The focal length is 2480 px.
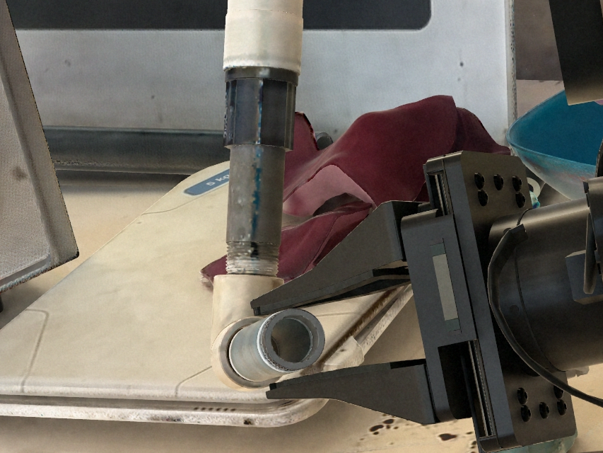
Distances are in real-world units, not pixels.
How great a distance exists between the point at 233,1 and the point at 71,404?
28.4 cm

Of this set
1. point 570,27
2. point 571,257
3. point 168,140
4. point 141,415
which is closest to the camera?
point 570,27

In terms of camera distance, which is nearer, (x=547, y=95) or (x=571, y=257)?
(x=571, y=257)

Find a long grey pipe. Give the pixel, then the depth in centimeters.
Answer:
[254, 166], 96.3 centimeters

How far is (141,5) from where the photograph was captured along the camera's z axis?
60.30 inches

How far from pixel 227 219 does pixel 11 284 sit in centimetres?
37.6

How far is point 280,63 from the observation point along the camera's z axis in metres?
0.965

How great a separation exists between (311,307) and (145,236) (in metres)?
0.169

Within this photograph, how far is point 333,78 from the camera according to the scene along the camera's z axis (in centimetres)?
146.2

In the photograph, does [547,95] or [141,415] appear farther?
[547,95]

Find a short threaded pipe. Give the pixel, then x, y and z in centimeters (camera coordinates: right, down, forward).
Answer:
(290, 350), at (-0.4, 4.4, 89.6)

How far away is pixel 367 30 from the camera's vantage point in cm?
144.4

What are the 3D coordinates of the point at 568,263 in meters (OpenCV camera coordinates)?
(0.088, 0.012, 0.819)

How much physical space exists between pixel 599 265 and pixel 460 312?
0.302 ft

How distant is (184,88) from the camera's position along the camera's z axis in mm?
1523

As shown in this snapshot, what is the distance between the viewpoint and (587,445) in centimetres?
109.0

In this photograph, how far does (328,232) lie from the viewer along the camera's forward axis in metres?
1.203

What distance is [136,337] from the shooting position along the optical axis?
1.212m

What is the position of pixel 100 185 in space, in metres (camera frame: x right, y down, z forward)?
(-0.123, -0.025, 1.514)
